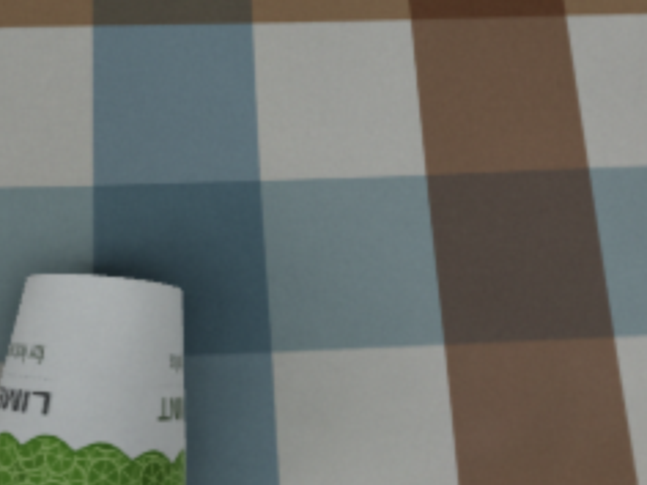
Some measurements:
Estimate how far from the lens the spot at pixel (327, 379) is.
Seen from the camera, the spot at pixel (327, 379) lies at a depth of 0.264 m.

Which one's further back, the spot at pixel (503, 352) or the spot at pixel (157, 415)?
Between the spot at pixel (157, 415) and the spot at pixel (503, 352), the one that lies farther from the camera is the spot at pixel (503, 352).

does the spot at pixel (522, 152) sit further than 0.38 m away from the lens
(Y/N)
N

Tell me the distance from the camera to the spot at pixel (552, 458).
Seen from the camera, the spot at pixel (552, 458) lies at a depth of 0.281 m.

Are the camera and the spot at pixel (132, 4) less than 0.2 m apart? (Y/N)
N

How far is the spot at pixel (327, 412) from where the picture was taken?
The spot at pixel (327, 412) sits 0.263 m from the camera.

